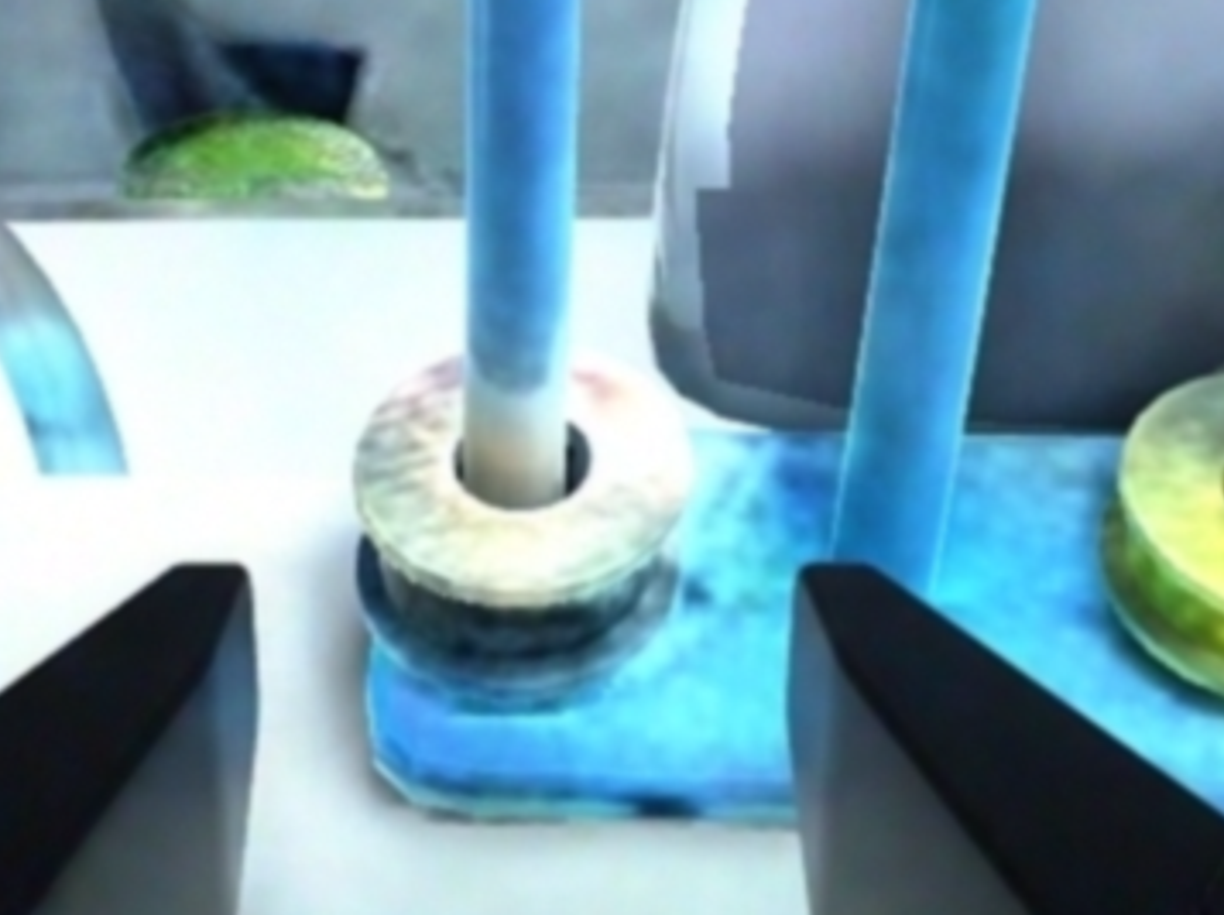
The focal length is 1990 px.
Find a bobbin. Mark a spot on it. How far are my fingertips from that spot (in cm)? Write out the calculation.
Where the fingertips would meet: at (522, 649), depth ≈ 11.2 cm
Bobbin: at (567, 604), depth ≈ 12.8 cm
Ahead = object depth - fingertip depth = 12.8 - 11.2 = 1.6 cm
Right of the fingertips ≈ 0.3 cm
Down from the fingertips ≈ -0.1 cm
Distance = √(ahead² + right² + down²) = √(1.6² + 0.3² + (-0.1)²) = 1.6 cm
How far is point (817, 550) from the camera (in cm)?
14.1
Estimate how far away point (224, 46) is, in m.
0.79
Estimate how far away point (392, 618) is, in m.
0.13
